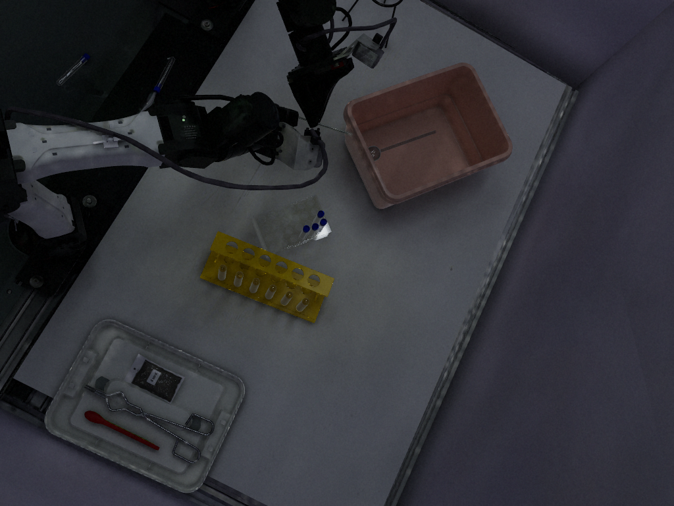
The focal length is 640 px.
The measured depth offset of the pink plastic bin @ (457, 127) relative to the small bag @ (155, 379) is 8.9 inches.
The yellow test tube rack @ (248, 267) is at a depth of 48.5 inches.
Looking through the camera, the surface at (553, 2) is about 52.7 inches away.
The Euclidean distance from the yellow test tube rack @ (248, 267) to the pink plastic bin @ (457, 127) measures 21.2 inches.
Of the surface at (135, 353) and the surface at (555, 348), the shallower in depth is the surface at (555, 348).
